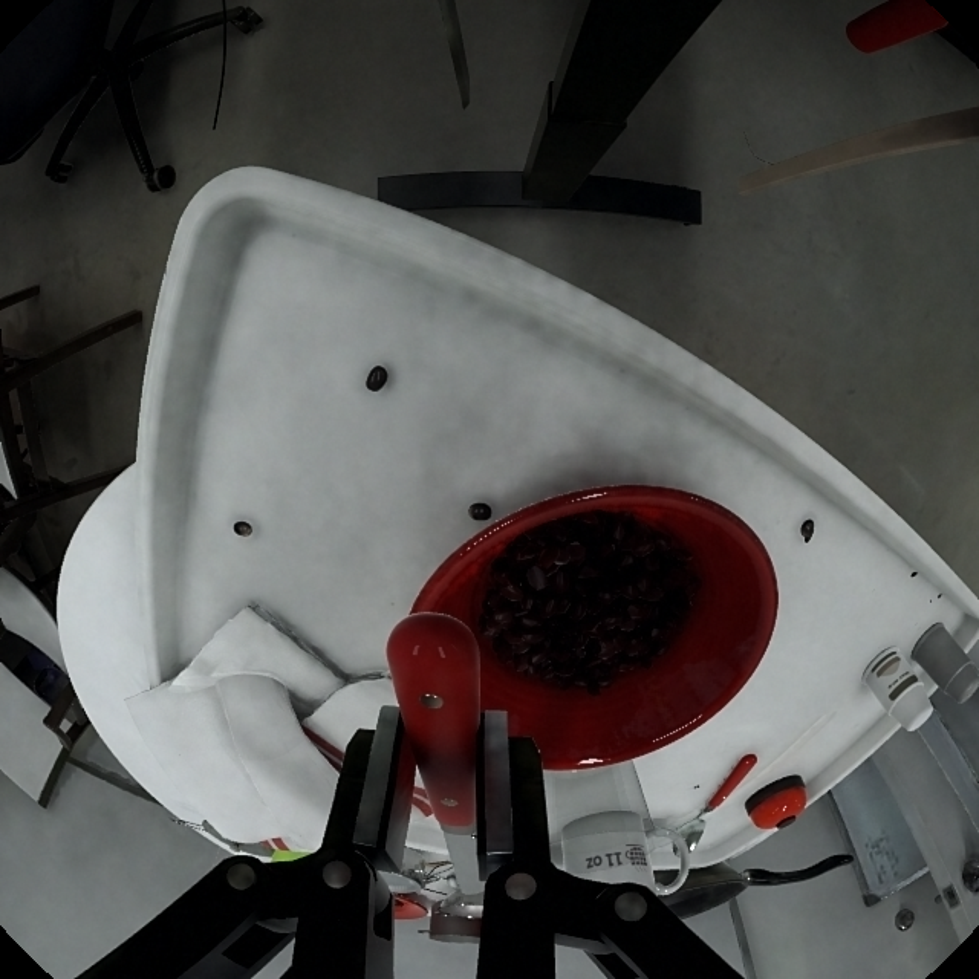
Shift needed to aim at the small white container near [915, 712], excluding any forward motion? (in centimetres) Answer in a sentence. For the TCP to aim directly at the small white container near [915, 712], the required in-plane correction is 33.2 centimeters to the right and 14.0 centimeters down.
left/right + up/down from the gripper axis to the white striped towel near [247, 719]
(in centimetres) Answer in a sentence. To center the white striped towel near [247, 719] on the tool axis, the gripper moves 13.8 centimeters to the left and 12.7 centimeters down.
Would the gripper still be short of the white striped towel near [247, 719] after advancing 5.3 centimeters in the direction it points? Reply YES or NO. YES
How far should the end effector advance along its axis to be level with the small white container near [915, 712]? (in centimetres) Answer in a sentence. Along the gripper's pointing direction, the small white container near [915, 712] lies ahead of the fingertips by 4.6 centimeters.
